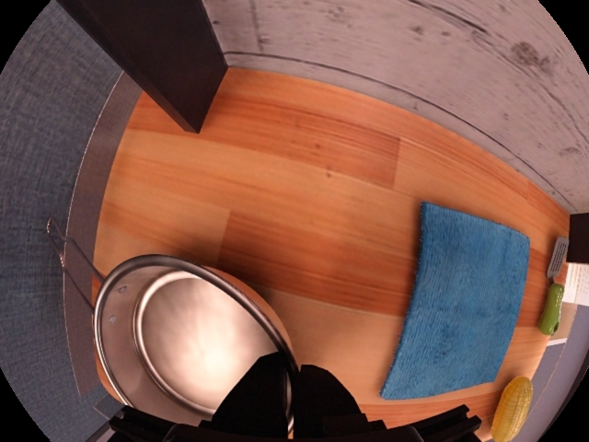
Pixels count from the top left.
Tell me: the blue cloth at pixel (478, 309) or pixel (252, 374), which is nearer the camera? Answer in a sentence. Between pixel (252, 374) and the blue cloth at pixel (478, 309), the nearer to the camera turns out to be pixel (252, 374).
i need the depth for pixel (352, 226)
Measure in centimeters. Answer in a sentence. In this image, the depth of pixel (352, 226) is roughly 10 cm.
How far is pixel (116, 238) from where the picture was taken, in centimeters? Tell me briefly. The depth of pixel (116, 238) is 10 cm.
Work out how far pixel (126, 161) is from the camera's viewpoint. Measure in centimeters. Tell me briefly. Pixel (126, 161) sits 11 cm from the camera.
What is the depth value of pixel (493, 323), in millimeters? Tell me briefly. The distance from the camera to pixel (493, 323) is 93 mm.
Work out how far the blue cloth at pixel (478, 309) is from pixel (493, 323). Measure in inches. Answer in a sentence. Going straight from the blue cloth at pixel (478, 309) to pixel (493, 323) covers 1 in.
